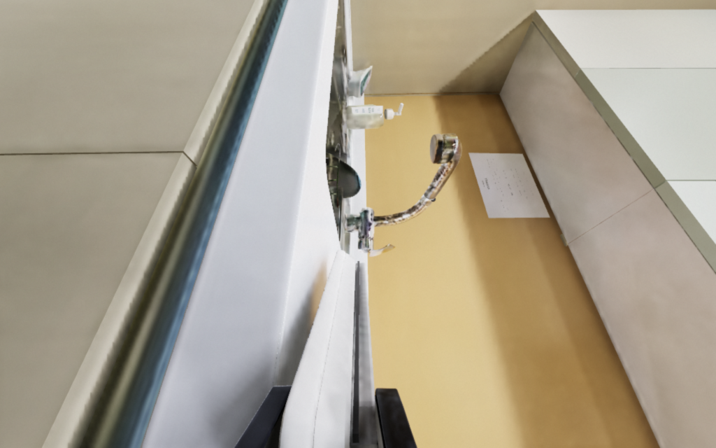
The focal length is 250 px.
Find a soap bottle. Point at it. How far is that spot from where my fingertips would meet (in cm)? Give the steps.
Where the fingertips would meet: pixel (334, 415), depth ≈ 8.0 cm
Soap bottle: pixel (367, 117), depth ≈ 85.5 cm
Forward = object depth - fingertip depth = 85.5 - 8.0 = 77.5 cm
Right of the fingertips ≈ 4.0 cm
Down from the fingertips ≈ -42.8 cm
Total distance = √(forward² + right² + down²) = √(77.5² + 4.0² + (-42.8)²) = 88.6 cm
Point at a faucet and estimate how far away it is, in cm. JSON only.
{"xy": [450, 145], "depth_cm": 49.8}
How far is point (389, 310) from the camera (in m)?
0.708
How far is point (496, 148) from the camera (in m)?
1.010
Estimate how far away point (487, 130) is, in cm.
106.1
